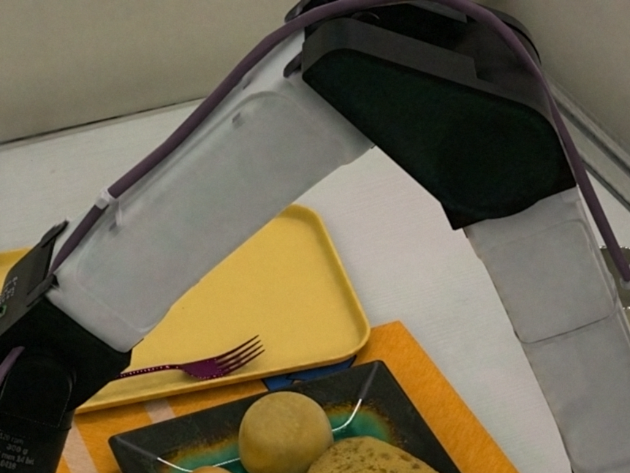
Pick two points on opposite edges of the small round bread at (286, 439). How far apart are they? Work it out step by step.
True span ≈ 5.7 cm
Opposite edges: (247, 412), (314, 460)
Span in the image = √((314 - 247)² + (460 - 412)²) = 82 px
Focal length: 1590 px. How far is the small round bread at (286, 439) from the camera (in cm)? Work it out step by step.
Depth = focal length · true span / span in the image = 1590 · 5.7 / 82 = 110.5 cm
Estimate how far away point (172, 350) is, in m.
1.204
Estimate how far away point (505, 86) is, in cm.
70.7
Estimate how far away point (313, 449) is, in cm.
106.0
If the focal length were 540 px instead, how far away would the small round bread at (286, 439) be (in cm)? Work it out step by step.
Depth = focal length · true span / span in the image = 540 · 5.7 / 82 = 37.5 cm
